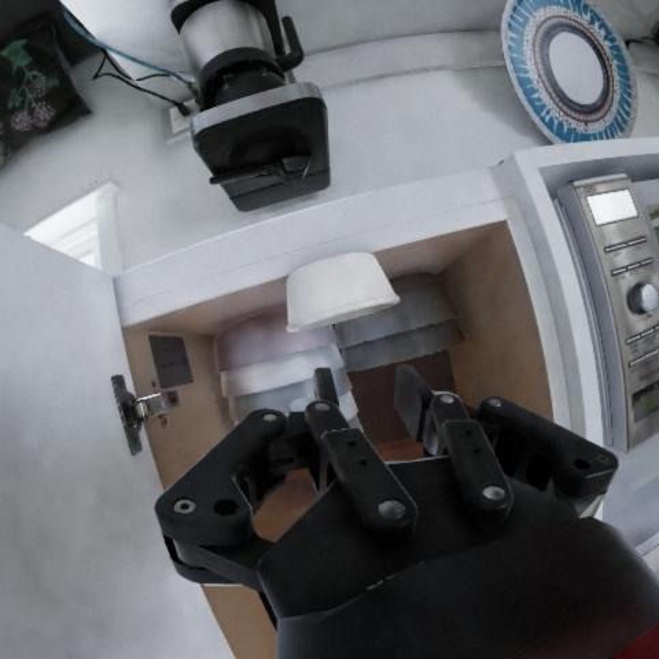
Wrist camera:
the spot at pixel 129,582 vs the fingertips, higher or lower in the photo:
lower
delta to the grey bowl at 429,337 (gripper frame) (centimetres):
right: 13.1, down: 4.7, forward: 22.5
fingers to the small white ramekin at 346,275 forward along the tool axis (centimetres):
9.3
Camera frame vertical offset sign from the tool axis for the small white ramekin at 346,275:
up
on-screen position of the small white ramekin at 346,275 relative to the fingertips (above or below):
above
